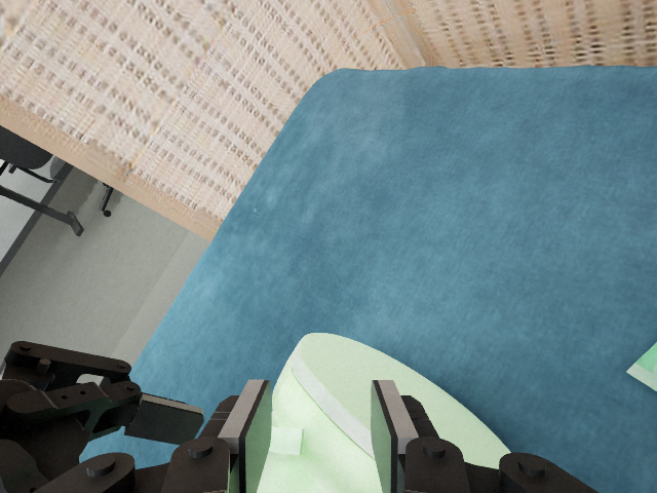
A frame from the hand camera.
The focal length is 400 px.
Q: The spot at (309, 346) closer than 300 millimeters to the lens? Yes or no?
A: yes
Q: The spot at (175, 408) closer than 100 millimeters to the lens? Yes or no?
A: no
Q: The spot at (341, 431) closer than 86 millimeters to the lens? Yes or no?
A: no
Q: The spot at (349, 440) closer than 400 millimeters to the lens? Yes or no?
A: yes
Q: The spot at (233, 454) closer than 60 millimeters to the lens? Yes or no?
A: no
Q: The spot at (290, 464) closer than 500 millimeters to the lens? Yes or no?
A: yes
